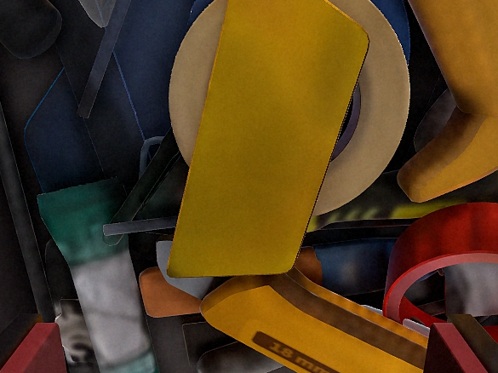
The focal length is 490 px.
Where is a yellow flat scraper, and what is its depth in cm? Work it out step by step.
Pixel: (283, 124)
Edge pixels: (199, 124), (332, 155)
Size in the image = √((332 − 199)² + (155 − 124)²) = 137 px
Physical size ≈ 4.2 cm
Depth = focal length × physical size / size in the image = 490 × 4.2 / 137 = 15.0 cm
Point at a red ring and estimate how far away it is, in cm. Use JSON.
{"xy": [483, 233], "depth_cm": 16.4}
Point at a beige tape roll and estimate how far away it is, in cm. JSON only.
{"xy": [386, 97], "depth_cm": 14.6}
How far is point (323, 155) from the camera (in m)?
0.15
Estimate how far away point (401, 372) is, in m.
0.18
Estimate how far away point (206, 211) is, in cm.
15.8
